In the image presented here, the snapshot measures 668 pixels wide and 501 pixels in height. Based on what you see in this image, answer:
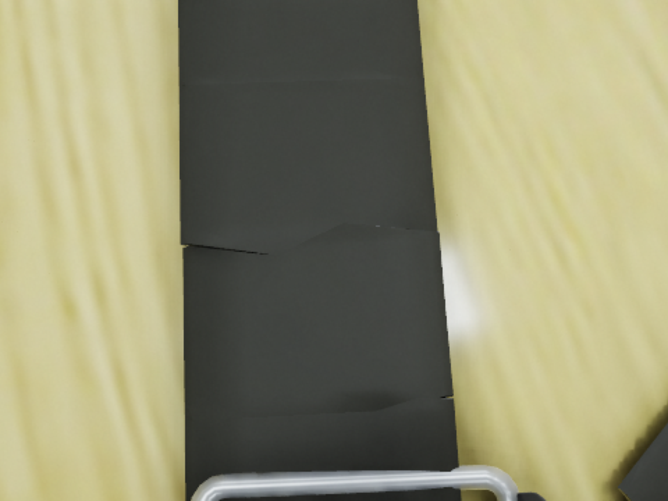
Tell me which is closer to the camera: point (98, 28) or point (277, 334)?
point (277, 334)

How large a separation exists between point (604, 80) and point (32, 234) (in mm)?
96

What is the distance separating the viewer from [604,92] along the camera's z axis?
0.127m

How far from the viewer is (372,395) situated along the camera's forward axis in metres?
0.106

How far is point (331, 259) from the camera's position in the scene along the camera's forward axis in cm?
11.1

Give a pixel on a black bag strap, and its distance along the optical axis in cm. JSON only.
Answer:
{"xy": [270, 178], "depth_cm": 11.4}

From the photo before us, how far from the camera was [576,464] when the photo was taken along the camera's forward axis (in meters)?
0.115

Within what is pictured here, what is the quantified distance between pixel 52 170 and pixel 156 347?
0.033 metres

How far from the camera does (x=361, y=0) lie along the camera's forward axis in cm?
12.1

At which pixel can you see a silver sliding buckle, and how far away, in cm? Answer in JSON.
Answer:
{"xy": [397, 478], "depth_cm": 10.4}

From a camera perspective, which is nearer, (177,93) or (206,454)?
(206,454)

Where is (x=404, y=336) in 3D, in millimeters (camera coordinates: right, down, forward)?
(10, 12, 108)

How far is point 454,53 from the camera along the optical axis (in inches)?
5.06

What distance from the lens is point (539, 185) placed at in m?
0.124

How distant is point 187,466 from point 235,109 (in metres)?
0.052

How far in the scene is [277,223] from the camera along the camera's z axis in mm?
113

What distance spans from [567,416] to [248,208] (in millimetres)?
57

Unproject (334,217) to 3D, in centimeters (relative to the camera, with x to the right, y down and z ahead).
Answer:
(0.0, -0.5, 11.3)
